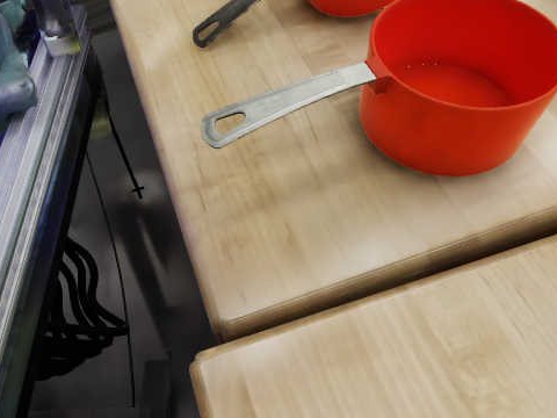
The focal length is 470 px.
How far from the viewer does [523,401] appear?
18.2cm

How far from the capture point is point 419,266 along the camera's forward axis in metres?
0.217

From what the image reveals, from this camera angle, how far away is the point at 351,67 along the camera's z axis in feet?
0.706

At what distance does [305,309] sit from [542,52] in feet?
0.553

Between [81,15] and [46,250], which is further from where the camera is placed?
[81,15]

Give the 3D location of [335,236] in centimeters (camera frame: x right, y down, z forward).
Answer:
(2.6, 1.3, 22.2)

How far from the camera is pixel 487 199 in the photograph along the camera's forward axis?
9.20 inches

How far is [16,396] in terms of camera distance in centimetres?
23.1

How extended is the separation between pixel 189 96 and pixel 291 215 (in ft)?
0.329

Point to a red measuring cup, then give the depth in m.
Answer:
[420, 52], 0.277 m

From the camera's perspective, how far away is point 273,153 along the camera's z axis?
24.9 cm

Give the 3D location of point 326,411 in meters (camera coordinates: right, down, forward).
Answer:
(0.018, 0.076, 0.179)

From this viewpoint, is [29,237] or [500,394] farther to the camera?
[29,237]

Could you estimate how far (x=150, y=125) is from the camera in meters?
0.264

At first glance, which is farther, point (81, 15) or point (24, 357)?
point (81, 15)

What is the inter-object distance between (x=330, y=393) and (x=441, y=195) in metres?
0.110

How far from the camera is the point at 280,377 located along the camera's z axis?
0.185 m

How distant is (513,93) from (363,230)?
119mm
